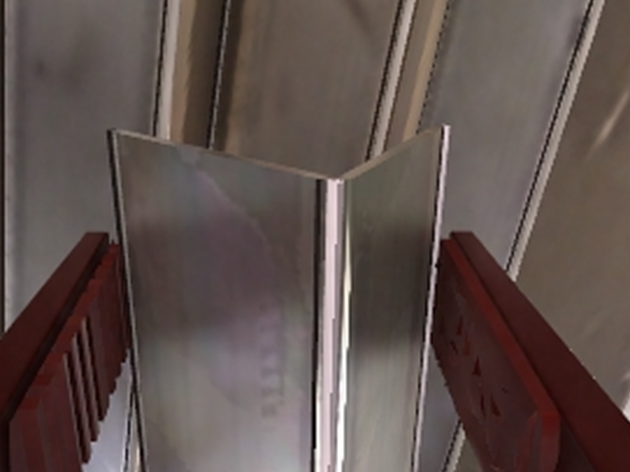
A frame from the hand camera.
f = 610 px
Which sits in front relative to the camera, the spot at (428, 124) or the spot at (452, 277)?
spot at (452, 277)

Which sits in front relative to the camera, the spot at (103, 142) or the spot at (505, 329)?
spot at (505, 329)

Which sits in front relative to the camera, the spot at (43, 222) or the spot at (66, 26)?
spot at (66, 26)

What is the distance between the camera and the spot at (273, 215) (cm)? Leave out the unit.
8.0

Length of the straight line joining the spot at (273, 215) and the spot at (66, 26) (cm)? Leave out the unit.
8.8

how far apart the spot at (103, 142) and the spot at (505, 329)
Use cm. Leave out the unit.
10.3

